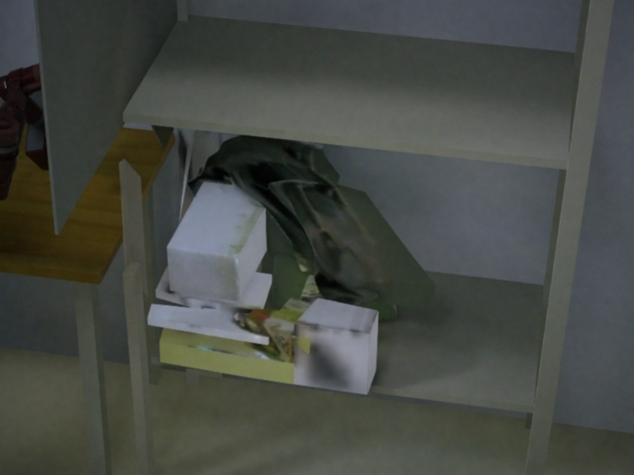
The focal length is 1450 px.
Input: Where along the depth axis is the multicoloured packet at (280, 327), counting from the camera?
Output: 3.15 metres
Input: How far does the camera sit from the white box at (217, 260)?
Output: 3.18 metres
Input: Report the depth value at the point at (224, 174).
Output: 3.39 metres
